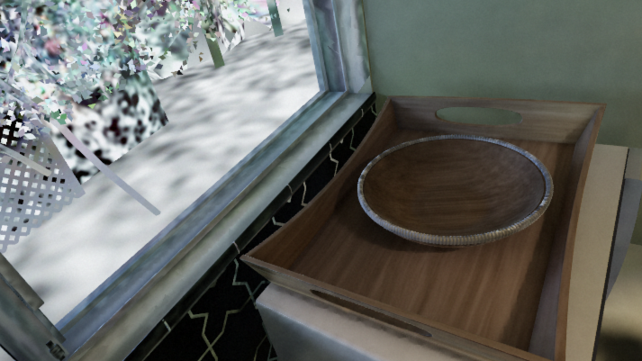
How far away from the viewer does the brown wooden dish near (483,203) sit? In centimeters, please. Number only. 61
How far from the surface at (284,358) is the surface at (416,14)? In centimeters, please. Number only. 70
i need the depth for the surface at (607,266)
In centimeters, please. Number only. 51
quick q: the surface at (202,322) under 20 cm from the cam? no
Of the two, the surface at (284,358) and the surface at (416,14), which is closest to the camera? surface at (284,358)
